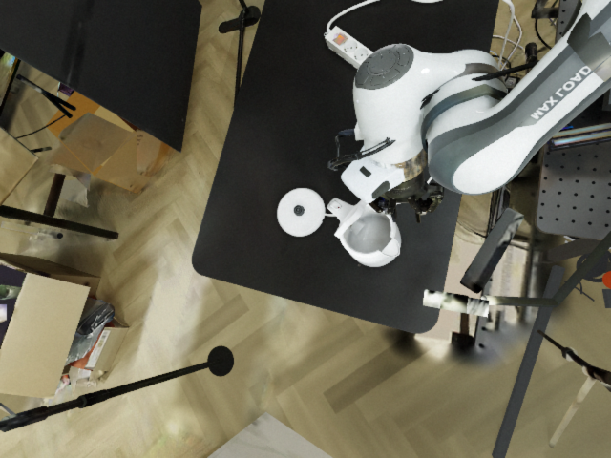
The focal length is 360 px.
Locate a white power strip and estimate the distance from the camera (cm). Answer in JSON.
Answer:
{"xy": [352, 52], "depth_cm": 101.4}

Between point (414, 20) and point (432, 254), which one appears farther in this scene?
point (414, 20)

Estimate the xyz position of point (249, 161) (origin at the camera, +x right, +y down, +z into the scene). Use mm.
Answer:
(-167, -201, 1064)

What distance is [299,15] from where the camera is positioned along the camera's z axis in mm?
1116

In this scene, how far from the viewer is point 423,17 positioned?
39.31 inches

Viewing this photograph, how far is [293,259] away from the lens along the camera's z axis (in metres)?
0.968

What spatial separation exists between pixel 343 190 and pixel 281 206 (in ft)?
0.578

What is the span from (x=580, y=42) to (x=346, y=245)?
539 millimetres

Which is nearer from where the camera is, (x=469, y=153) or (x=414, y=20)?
(x=469, y=153)

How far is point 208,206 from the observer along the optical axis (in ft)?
3.523

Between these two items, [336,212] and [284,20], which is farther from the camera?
[284,20]

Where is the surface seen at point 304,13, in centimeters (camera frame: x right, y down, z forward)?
(-0.4, -67.1, 111.2)

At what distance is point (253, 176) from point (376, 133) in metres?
0.648

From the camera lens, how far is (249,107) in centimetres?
110.2

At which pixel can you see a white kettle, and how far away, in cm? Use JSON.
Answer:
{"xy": [370, 243], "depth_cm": 89.3}

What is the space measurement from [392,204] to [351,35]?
2.197 ft

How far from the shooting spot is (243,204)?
1042 millimetres

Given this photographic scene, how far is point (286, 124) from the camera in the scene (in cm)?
105.4

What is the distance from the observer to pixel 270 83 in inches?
43.19
